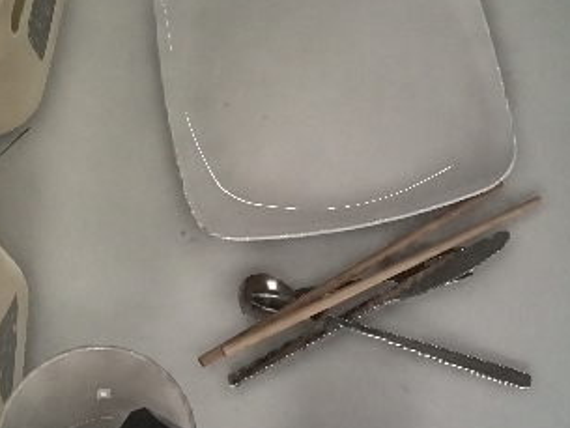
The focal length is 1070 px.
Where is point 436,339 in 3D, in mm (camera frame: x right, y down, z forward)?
(101, 83, 715)

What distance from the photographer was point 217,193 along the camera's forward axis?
0.746m

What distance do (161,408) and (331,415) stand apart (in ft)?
0.411

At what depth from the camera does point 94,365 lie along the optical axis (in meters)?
0.631

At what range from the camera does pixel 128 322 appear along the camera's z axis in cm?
73.2

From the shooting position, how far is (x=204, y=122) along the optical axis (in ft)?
2.524

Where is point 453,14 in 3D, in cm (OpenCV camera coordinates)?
(12.2, -14.5, 78.3)

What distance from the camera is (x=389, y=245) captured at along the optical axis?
72.3cm

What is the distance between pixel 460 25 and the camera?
77.9 cm

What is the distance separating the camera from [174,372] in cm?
71.9

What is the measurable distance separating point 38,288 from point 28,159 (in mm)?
98

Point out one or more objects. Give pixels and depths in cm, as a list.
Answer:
- silver spoon (518,376): 70.1 cm
- silver knife (443,273): 71.6 cm
- brown wooden chopstick (326,301): 70.3 cm
- white square plate (258,71): 77.9 cm

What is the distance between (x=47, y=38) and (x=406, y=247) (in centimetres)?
29.8

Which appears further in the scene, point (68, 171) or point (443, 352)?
point (68, 171)

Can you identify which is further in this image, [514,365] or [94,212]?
[94,212]

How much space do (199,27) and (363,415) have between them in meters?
0.308

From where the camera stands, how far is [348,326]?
70.7cm
